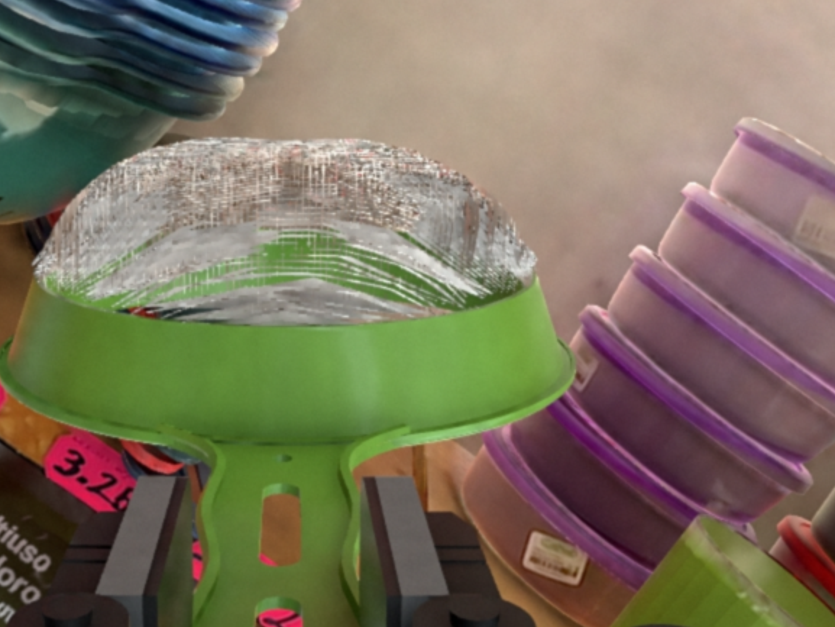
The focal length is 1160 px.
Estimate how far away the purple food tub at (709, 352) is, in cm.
50.7
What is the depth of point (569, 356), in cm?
29.7
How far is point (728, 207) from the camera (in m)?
0.509
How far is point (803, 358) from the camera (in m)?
0.496
